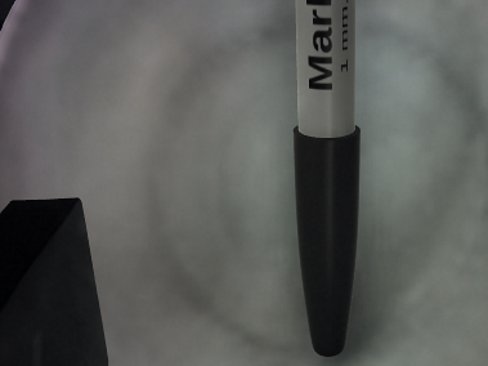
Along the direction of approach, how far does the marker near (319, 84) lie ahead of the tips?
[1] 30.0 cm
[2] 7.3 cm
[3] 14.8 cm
[2] 7.3 cm
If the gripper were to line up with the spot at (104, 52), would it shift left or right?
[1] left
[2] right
[1] left
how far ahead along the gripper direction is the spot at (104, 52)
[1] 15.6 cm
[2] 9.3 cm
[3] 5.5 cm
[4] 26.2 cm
[2] 9.3 cm
